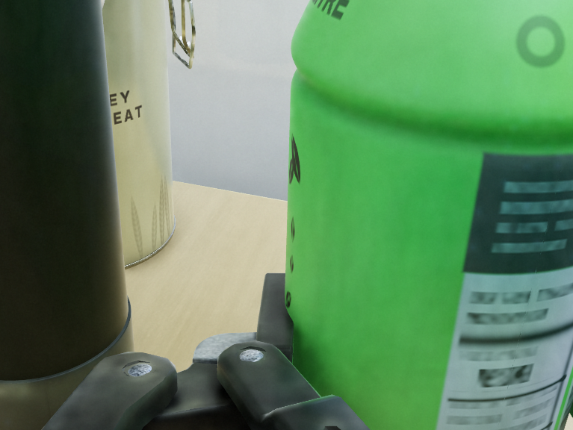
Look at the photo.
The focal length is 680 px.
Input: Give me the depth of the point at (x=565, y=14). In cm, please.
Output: Approximately 9.3 cm.
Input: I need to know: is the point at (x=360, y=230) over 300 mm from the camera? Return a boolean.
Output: False
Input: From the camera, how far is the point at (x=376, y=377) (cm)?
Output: It's about 12.3 cm away.
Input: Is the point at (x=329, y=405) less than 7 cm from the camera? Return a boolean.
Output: False
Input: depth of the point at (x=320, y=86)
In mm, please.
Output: The point at (x=320, y=86) sits about 110 mm away.
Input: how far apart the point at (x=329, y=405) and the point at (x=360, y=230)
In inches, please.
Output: Just about 1.1 in.
